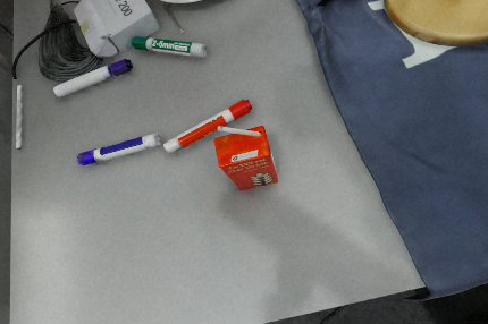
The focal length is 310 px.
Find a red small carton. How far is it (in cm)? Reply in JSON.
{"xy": [240, 161], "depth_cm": 28.2}
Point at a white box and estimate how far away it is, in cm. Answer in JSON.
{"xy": [108, 8], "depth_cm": 48.0}
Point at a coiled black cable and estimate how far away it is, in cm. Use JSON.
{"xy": [66, 42], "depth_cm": 52.0}
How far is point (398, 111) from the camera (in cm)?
34.0
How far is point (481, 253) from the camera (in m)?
0.279
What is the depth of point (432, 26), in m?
0.345
